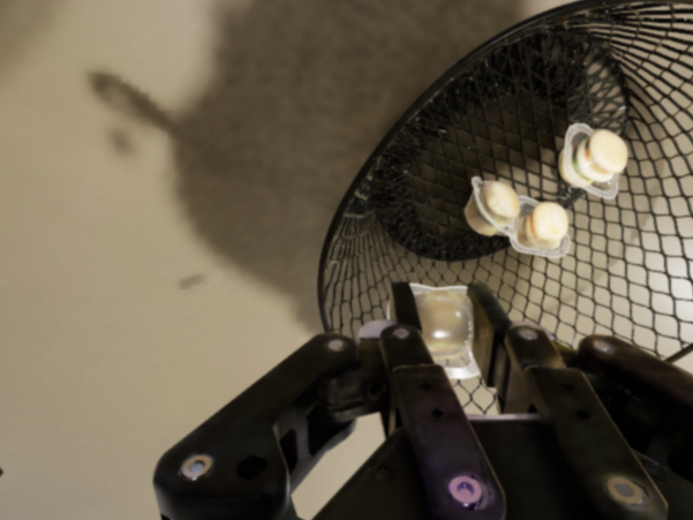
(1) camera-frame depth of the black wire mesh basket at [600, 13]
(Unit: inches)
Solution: 5.4 in from the camera.
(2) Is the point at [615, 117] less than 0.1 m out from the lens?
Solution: nope
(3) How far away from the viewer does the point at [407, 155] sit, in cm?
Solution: I'd estimate 25.9 cm.
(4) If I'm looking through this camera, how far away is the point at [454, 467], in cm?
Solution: Its depth is about 7.3 cm.
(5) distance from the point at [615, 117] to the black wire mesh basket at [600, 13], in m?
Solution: ~0.125 m
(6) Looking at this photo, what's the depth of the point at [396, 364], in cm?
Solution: About 10.8 cm.
